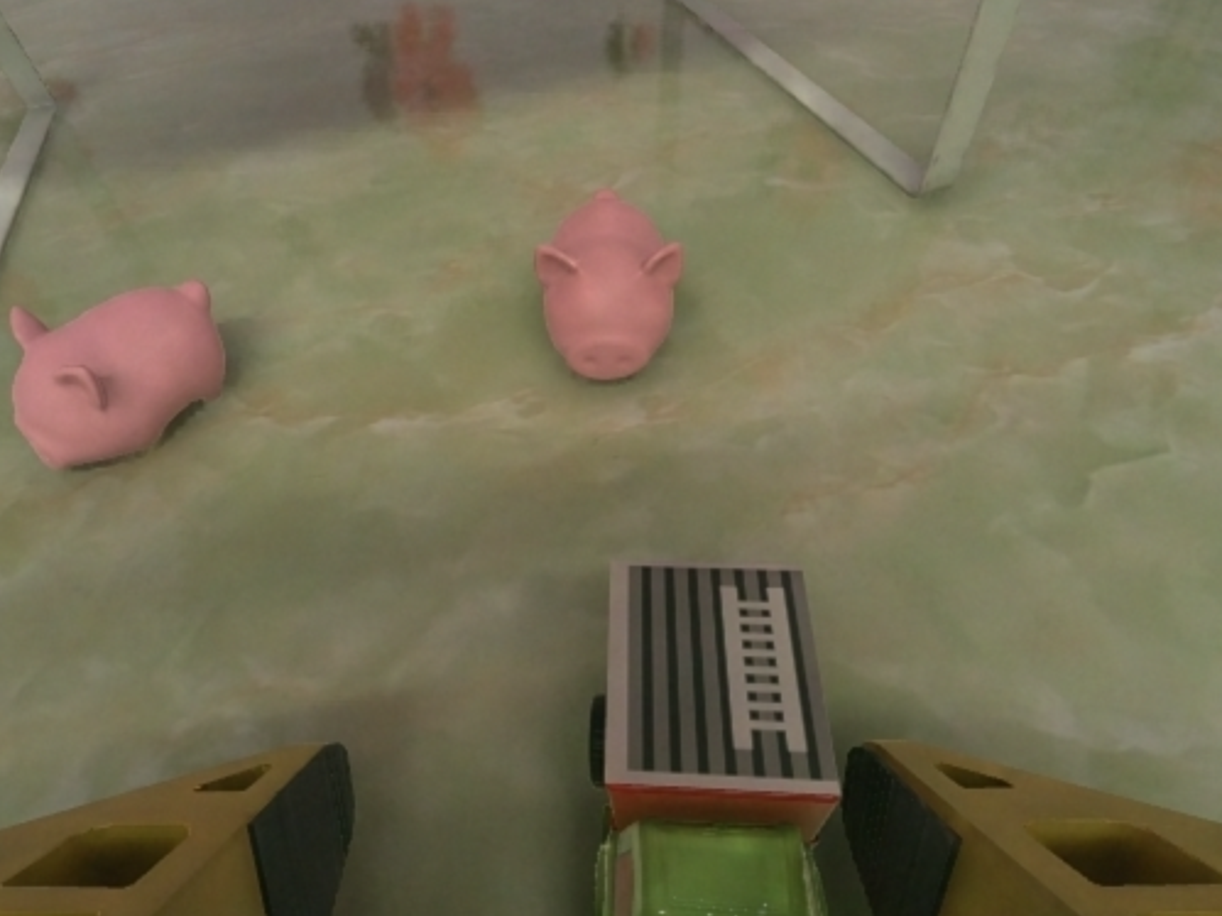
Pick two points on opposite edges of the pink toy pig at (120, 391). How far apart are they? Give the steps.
Real size ≈ 3.4 cm
Edge pixels: (107, 301), (129, 452)
Apparent size = √((129 - 107)² + (452 - 301)²) = 153 px
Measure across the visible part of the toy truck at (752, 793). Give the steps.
Real size ≈ 2.5 cm
Edge pixels: (607, 793), (839, 793)
Apparent size = 839 - 607 = 232 px
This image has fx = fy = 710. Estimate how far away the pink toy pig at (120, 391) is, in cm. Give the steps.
Depth = focal length × real size / apparent size = 710 × 3.4 / 153 = 15.8 cm
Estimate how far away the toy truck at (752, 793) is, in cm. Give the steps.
Depth = focal length × real size / apparent size = 710 × 2.5 / 232 = 7.7 cm
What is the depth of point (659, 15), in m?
0.321
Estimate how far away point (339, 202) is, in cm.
23.3
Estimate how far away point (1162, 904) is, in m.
0.052
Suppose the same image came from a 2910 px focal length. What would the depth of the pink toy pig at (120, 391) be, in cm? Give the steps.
Depth = focal length × real size / apparent size = 2910 × 3.4 / 153 = 64.7 cm
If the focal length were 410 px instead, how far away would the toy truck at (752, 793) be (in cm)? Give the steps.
Depth = focal length × real size / apparent size = 410 × 2.5 / 232 = 4.4 cm
